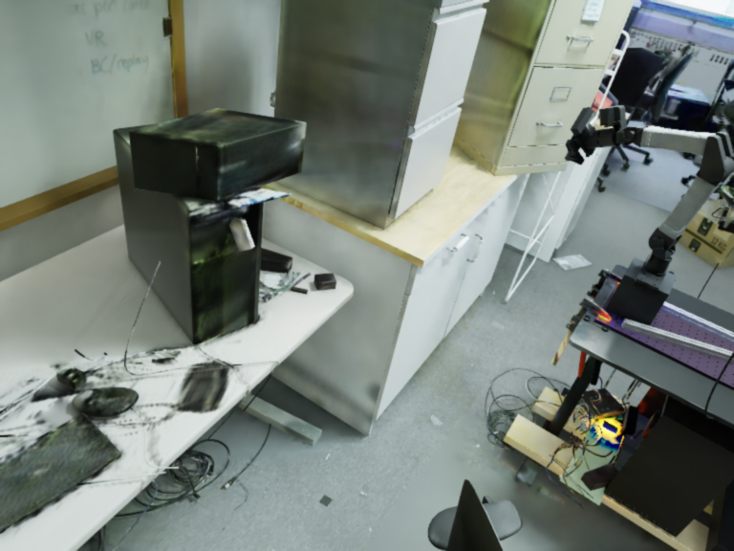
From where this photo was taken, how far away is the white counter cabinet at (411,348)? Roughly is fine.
Roughly 2.1 m
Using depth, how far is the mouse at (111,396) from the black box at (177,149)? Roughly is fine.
Roughly 0.6 m
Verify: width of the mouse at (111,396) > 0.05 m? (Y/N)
Y
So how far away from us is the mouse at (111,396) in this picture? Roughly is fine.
Roughly 1.2 m
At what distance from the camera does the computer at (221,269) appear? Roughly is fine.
Roughly 1.3 m
